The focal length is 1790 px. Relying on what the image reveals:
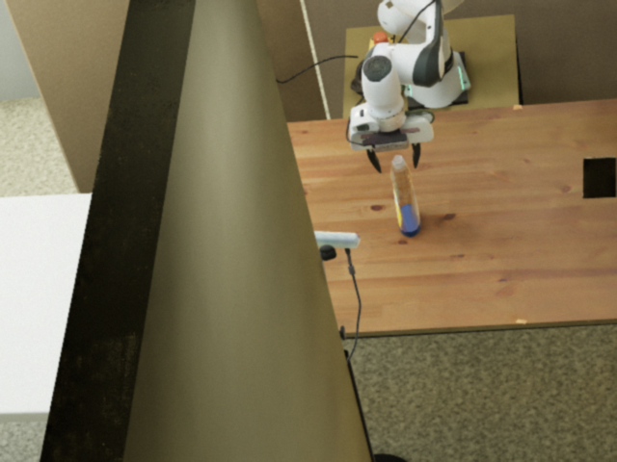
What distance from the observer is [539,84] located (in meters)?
5.626

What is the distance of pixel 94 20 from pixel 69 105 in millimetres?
264

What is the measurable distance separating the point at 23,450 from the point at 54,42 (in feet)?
3.943

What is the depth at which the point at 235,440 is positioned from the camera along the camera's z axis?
263.1cm

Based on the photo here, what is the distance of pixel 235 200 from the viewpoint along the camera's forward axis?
2741 mm

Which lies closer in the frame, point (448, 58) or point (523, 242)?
point (523, 242)

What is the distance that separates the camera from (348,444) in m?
3.697

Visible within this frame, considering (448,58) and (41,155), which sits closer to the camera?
(448,58)

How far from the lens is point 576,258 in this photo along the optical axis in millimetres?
4354

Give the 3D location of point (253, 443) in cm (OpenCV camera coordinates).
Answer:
(-8.5, 32.7, 275.2)

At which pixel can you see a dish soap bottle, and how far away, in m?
(410,225), 4.449 m

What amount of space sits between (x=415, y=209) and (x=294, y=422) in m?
1.415

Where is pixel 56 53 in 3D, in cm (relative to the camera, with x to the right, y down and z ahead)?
(-69.1, -48.8, 490.1)

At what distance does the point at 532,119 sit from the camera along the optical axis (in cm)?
469.2

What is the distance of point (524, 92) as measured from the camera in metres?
5.657

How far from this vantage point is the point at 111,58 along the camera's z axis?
16.537 ft

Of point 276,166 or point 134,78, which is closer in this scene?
point 134,78

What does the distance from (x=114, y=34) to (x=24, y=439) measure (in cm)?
121.4
